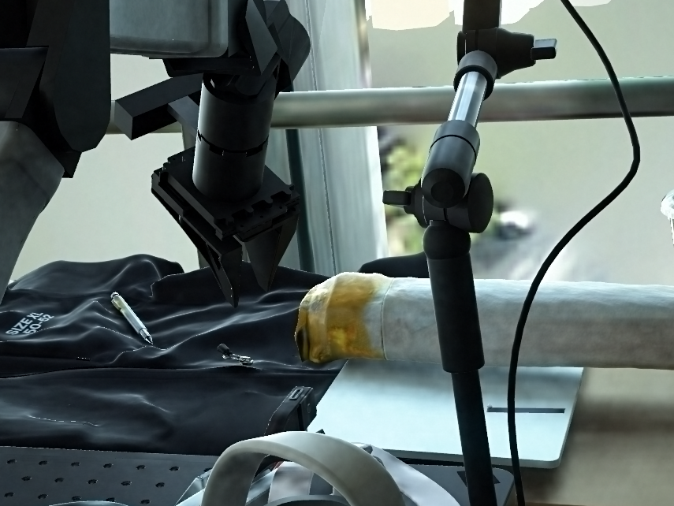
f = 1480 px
Estimate the camera's range to pixel (27, 389). Answer: about 4.3 ft
Give me the direct distance from pixel (131, 444) to the mechanical pencil at (118, 299). Answer: about 1.2 ft
How much farther into the scene does the mechanical pencil at (118, 299) lie than pixel (631, 496)? Answer: about 1.4 ft
